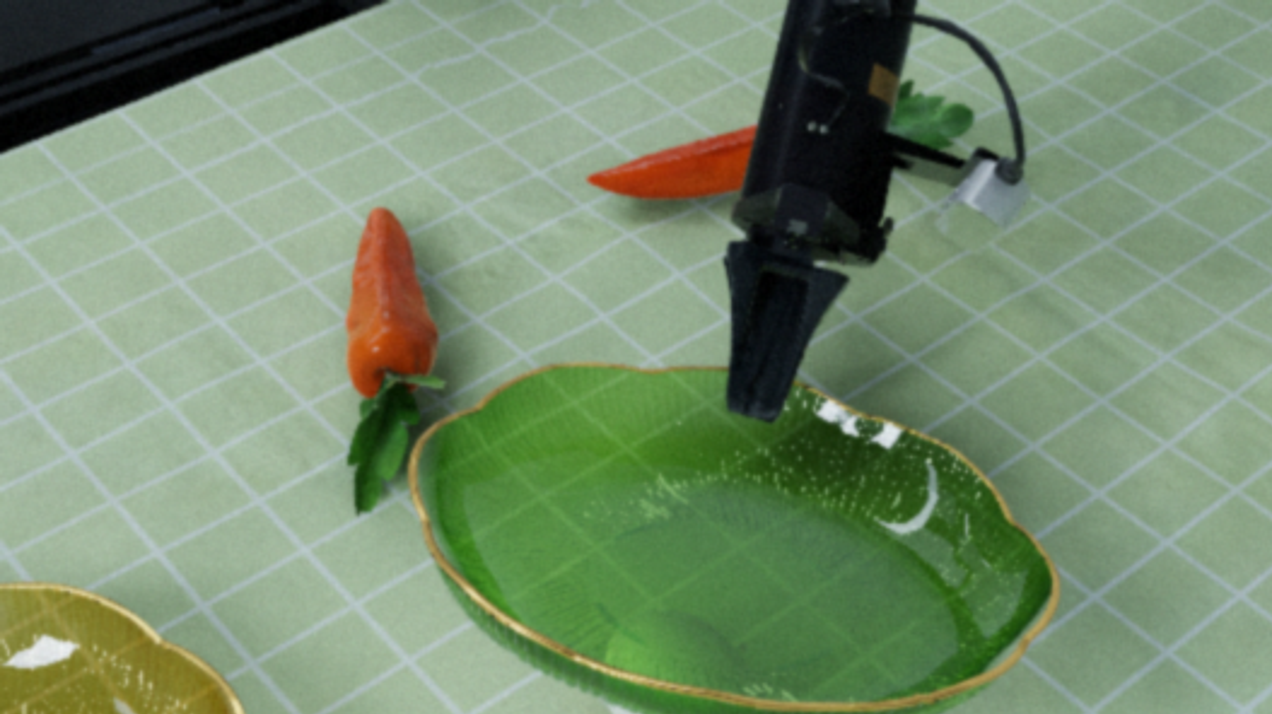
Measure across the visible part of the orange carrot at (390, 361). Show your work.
True size ≈ 3.8 cm
Opposite edges: (348, 362), (434, 360)
Size in the image = √((434 − 348)² + (362 − 360)²) = 86 px
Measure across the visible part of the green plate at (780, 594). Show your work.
True size ≈ 24.9 cm
Opposite edges: (408, 486), (1052, 619)
Size in the image = √((1052 − 408)² + (619 − 486)²) = 658 px
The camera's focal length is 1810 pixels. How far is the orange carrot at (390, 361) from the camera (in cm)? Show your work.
Depth = focal length × true size / size in the image = 1810 × 3.8 / 86 = 80.0 cm
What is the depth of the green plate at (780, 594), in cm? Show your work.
Depth = focal length × true size / size in the image = 1810 × 24.9 / 658 = 68.5 cm
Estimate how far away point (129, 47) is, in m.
1.130
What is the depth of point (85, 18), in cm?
114.2
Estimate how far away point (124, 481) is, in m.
0.796
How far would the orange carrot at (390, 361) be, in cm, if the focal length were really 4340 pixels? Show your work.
Depth = focal length × true size / size in the image = 4340 × 3.8 / 86 = 191.8 cm
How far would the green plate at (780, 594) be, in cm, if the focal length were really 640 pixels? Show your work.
Depth = focal length × true size / size in the image = 640 × 24.9 / 658 = 24.2 cm
